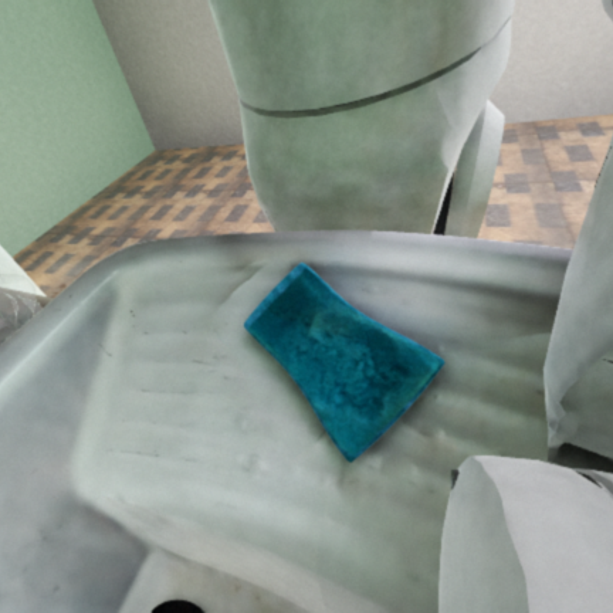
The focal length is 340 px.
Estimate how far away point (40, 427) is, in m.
0.244
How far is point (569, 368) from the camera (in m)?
0.099
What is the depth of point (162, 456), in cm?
25.6
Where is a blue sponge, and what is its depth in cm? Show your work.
Position in the image: (355, 399)
Edge pixels: (274, 288), (401, 415)
Size in pixels = √((401 - 274)² + (415 - 288)²) = 180 px
True size ≈ 11.4 cm
Depth = focal length · true size / size in pixels = 340 · 11.4 / 180 = 21.5 cm
